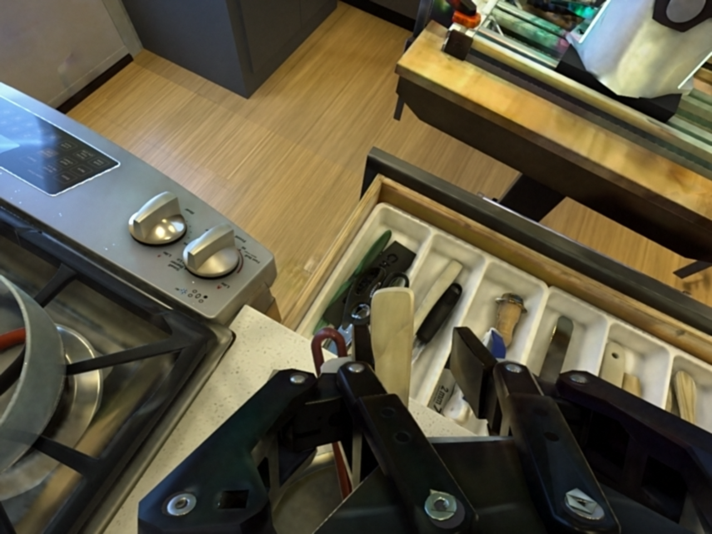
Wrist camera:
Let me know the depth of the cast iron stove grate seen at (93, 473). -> 10.9 inches
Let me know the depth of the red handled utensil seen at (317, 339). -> 8.1 inches
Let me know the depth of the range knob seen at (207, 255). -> 14.3 inches
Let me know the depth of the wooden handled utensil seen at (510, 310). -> 21.4 inches
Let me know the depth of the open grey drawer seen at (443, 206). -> 21.4 inches
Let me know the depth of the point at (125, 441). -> 11.3 inches
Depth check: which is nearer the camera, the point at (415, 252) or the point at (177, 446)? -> The point at (177, 446)
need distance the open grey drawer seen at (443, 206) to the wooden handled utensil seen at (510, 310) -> 7.1 inches
